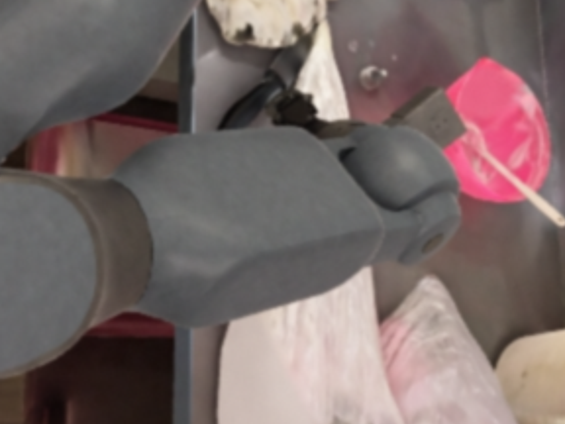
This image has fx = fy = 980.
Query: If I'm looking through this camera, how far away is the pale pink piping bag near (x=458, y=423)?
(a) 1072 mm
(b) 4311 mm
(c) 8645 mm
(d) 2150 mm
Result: (a) 1072 mm
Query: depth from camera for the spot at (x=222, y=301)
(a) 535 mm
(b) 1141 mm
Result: (a) 535 mm
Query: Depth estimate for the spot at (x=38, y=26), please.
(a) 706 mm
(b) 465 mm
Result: (b) 465 mm
